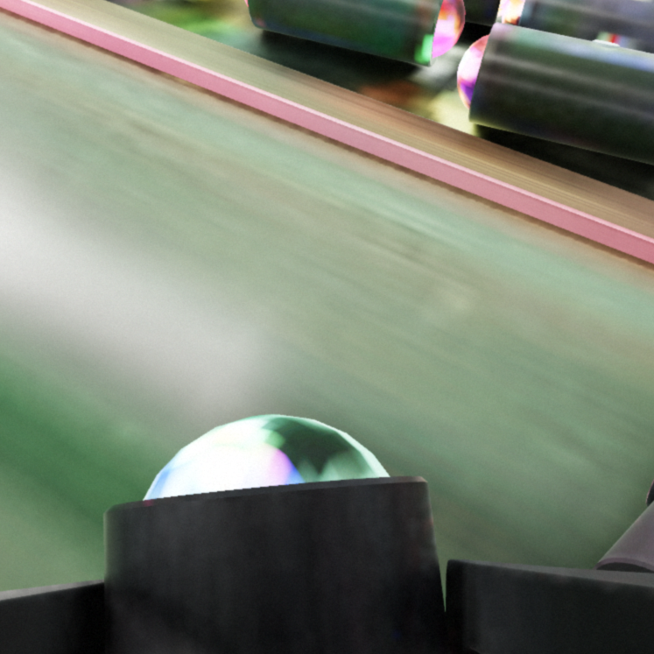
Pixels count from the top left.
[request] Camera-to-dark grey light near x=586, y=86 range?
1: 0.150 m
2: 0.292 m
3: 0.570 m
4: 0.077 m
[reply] 2
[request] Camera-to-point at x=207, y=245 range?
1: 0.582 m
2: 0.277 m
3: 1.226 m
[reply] 2
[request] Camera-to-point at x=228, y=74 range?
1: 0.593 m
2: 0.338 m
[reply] 2
